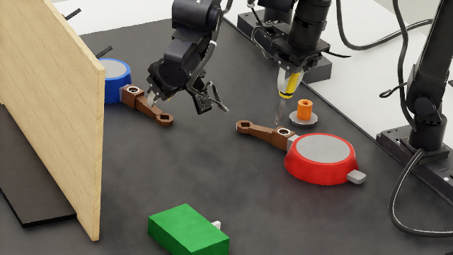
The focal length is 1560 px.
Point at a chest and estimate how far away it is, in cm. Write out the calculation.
Location: (207, 239)
Endpoints: (148, 229), (220, 229)
Size in pixels = 220 − 148 = 72 px
True size ≈ 12.5 cm
Distance from the camera = focal length × true size / size in pixels = 1560 × 12.5 / 72 = 270.8 cm
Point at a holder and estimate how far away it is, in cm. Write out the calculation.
Location: (305, 115)
Endpoints: (297, 104), (306, 127)
Size in pixels = √((306 − 297)² + (127 − 104)²) = 25 px
True size ≈ 4.8 cm
Distance from the camera = focal length × true size / size in pixels = 1560 × 4.8 / 25 = 299.5 cm
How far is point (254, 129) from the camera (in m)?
2.970
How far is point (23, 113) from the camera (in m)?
2.891
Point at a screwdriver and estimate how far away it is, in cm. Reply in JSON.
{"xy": [289, 95], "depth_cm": 288.1}
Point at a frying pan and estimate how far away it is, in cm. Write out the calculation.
Location: (336, 164)
Endpoints: (284, 159), (356, 159)
Size in pixels = 356 − 284 = 72 px
True size ≈ 13.3 cm
Distance from the camera = focal length × true size / size in pixels = 1560 × 13.3 / 72 = 288.2 cm
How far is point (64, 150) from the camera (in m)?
2.697
